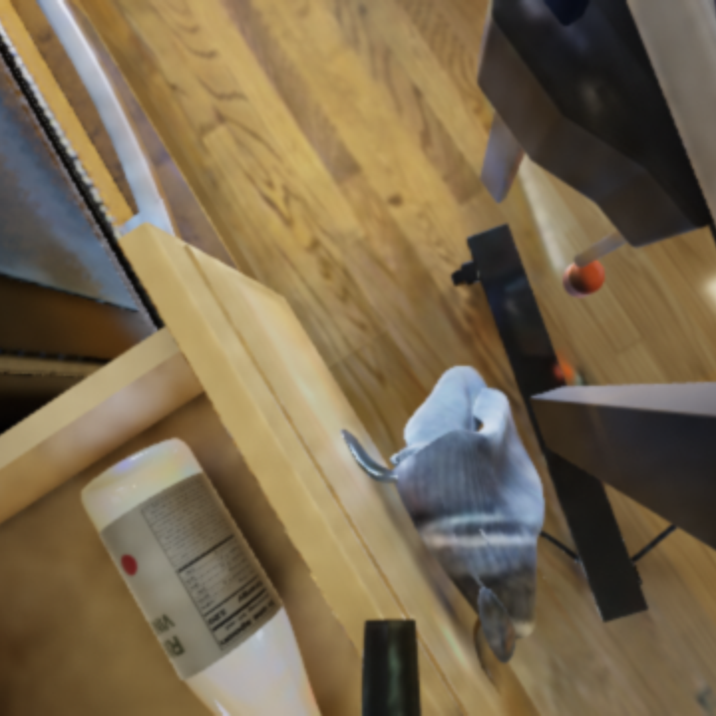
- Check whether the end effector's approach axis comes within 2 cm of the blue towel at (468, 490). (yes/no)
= no
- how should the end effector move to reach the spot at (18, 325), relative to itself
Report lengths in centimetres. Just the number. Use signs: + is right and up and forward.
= -20.6, +4.3, +19.4
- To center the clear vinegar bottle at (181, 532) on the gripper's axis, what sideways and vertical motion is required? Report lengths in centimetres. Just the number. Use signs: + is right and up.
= -9.4, -3.6
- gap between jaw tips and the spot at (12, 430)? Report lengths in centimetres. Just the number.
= 18.8
